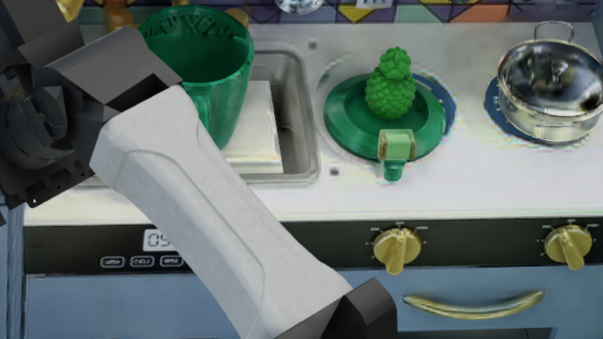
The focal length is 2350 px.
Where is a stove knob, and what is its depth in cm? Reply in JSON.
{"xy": [394, 246], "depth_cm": 193.2}
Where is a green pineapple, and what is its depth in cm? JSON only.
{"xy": [390, 97], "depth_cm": 195.8}
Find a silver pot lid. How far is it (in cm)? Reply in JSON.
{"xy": [538, 78], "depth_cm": 198.7}
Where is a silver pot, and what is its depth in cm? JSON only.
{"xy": [516, 114], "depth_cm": 198.5}
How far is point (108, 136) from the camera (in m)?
1.47
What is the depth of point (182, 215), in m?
1.46
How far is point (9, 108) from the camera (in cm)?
159.2
